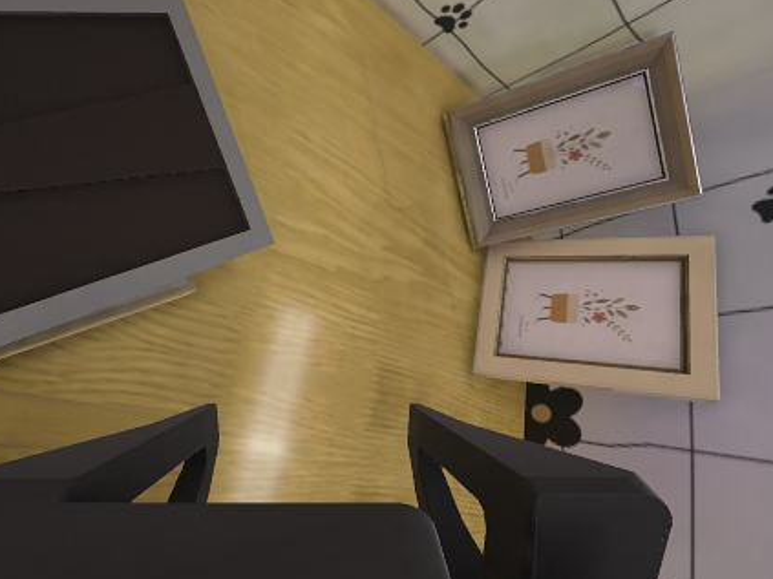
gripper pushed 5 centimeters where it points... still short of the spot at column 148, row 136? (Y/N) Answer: Y.
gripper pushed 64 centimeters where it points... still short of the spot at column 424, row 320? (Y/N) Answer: N.
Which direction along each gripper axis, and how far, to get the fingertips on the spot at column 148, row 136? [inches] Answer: 3.3 inches left / 3.5 inches up / 4.7 inches forward.
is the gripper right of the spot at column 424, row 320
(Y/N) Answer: N.
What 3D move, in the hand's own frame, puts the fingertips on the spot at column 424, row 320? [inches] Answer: 3.8 inches right / 2.7 inches down / 11.2 inches forward.
